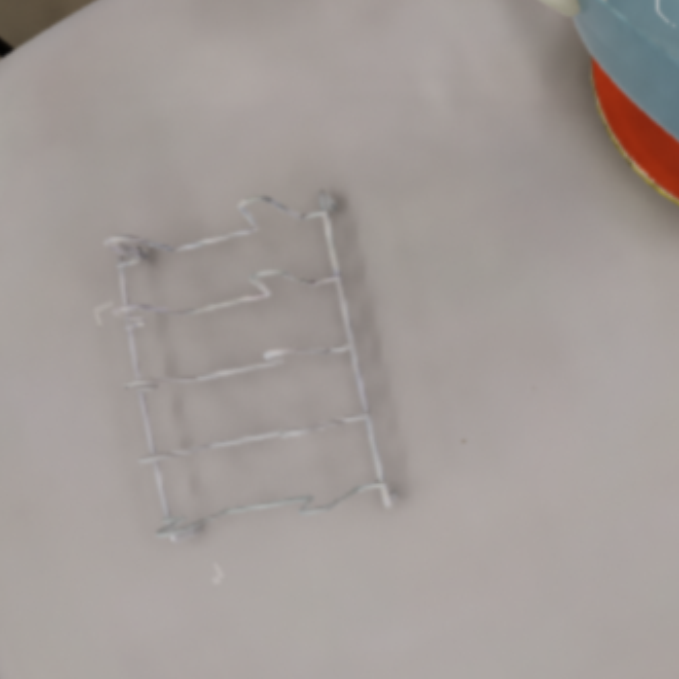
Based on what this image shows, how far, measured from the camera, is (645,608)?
0.381m

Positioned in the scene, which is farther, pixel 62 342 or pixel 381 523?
pixel 62 342

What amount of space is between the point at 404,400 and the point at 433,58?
0.238 metres

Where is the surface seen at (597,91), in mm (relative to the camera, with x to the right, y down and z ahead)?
(158, -155, 364)

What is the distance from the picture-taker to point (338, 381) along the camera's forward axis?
16.85 inches

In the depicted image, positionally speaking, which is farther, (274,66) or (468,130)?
(274,66)

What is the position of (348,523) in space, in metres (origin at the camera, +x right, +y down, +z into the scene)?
(0.004, 0.121, 0.422)

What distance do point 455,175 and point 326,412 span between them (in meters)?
0.179

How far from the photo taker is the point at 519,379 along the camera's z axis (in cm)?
40.6

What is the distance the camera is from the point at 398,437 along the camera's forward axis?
419 mm

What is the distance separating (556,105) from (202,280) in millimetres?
274

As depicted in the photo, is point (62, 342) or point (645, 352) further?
point (62, 342)

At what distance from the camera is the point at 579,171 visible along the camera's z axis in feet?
1.330

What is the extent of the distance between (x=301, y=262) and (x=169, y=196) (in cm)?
11.4

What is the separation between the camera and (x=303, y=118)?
1.457ft

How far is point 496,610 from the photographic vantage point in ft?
1.312

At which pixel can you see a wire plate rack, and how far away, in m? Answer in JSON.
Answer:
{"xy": [334, 256], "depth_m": 0.389}

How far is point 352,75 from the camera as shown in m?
0.439
